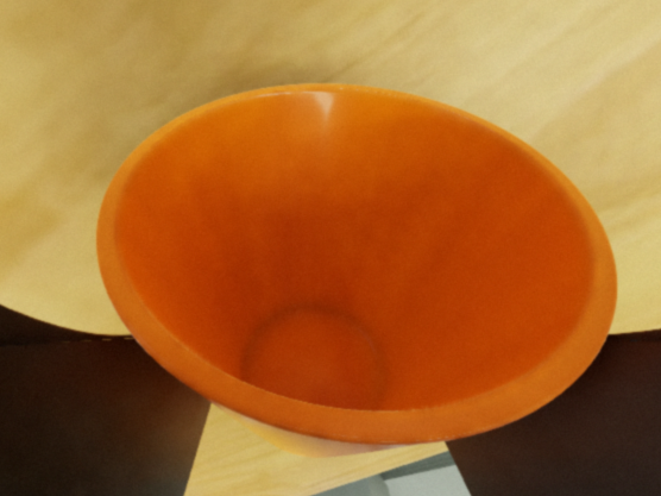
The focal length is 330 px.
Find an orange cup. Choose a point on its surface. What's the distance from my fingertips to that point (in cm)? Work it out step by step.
Where the fingertips would meet: at (312, 345), depth: about 10.7 cm
Orange cup: at (331, 325), depth: about 12.6 cm
Forward = object depth - fingertip depth = 12.6 - 10.7 = 1.9 cm
Right of the fingertips: about 0.8 cm
Down from the fingertips: about -0.2 cm
Distance = sqrt(forward^2 + right^2 + down^2) = sqrt(1.9^2 + 0.8^2 + (-0.2)^2) = 2.1 cm
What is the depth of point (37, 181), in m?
0.122
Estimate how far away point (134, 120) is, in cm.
11.1
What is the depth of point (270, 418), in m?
0.031
